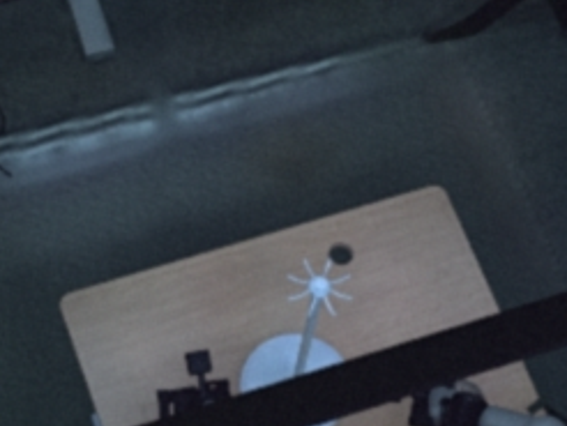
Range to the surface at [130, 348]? 387 centimetres or so.
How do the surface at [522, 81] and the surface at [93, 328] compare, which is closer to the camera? The nearer one is the surface at [93, 328].
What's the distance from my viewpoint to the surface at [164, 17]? 494 centimetres.
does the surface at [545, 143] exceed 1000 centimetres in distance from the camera no
